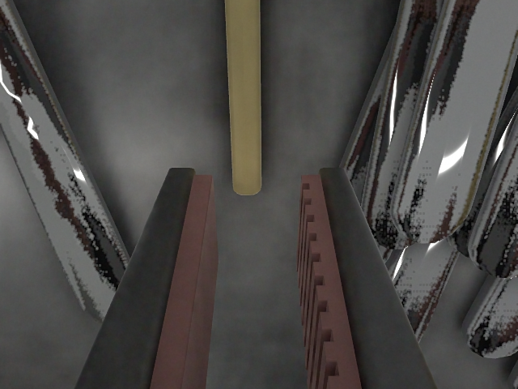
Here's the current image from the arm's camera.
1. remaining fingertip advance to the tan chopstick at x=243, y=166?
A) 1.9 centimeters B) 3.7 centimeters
A)
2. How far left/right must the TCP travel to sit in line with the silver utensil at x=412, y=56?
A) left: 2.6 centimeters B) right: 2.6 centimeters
B)
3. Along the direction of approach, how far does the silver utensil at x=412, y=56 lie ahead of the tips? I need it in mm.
14 millimeters
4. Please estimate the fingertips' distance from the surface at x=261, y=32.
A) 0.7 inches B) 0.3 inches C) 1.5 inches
C)
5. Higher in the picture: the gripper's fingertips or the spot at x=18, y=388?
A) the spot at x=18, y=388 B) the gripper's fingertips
B)
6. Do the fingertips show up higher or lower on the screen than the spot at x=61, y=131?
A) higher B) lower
B)
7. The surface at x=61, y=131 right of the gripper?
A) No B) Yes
A)
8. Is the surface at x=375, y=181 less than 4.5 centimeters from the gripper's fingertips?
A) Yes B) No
A)
